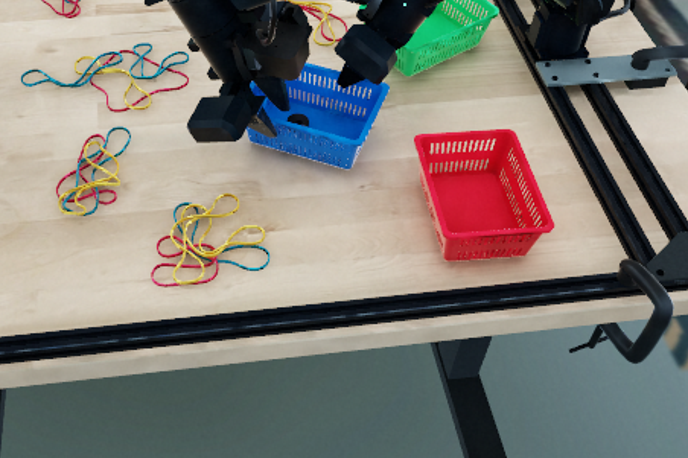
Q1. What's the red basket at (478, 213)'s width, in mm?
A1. 116mm wide.

